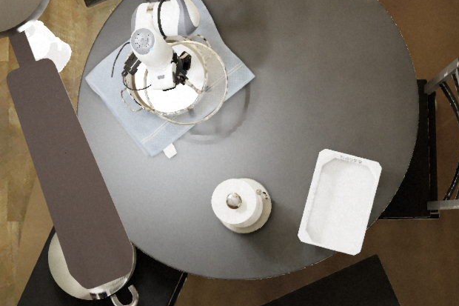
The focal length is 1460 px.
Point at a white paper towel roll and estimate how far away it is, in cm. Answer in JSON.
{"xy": [229, 215], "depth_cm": 415.5}
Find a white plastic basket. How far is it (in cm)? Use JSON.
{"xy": [354, 194], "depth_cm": 442.6}
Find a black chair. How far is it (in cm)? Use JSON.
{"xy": [420, 180], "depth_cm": 473.3}
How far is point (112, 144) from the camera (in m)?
4.49
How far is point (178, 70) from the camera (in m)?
4.13
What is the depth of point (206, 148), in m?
4.47
